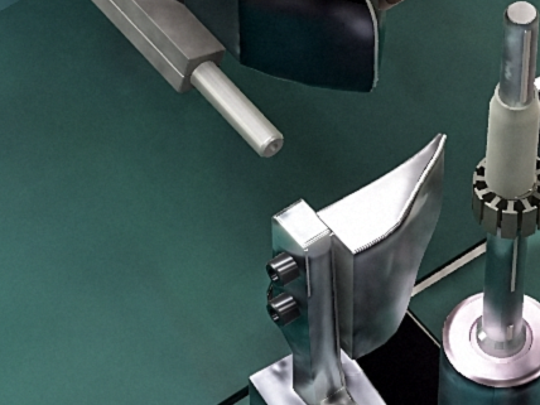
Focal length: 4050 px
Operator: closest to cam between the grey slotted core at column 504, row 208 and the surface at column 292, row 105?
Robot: The grey slotted core at column 504, row 208 is nearer the lens.
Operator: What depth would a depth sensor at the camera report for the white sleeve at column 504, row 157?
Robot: That's 87.0 cm.
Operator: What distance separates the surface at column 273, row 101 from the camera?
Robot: I'd say 104.4 cm.
